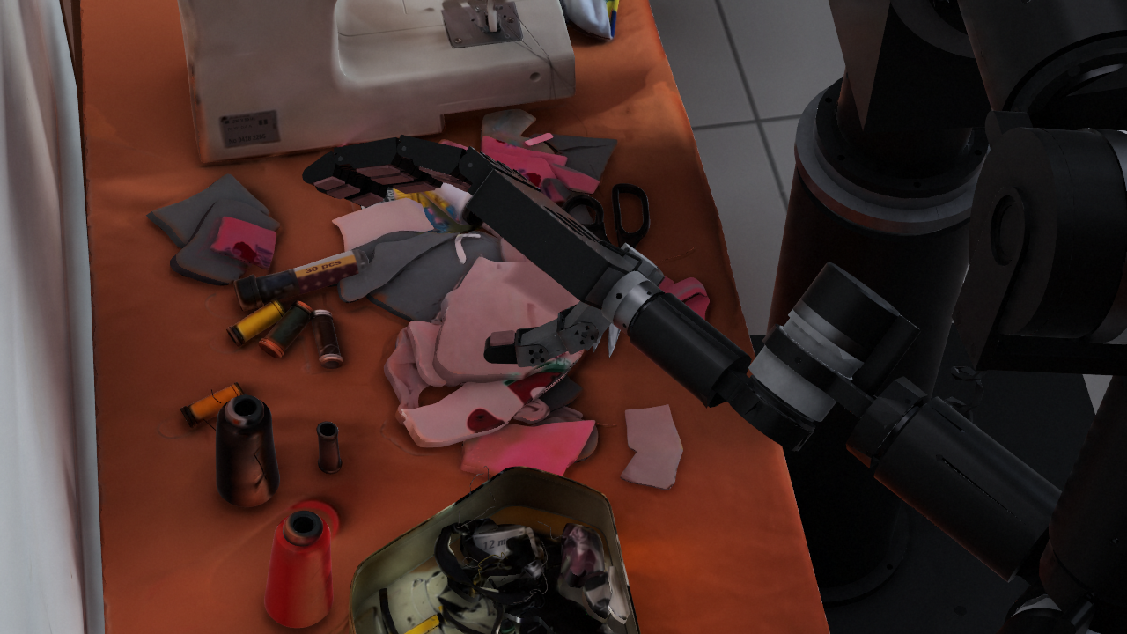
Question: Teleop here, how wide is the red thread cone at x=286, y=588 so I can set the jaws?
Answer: For the red thread cone at x=286, y=588, the width is 5 cm.

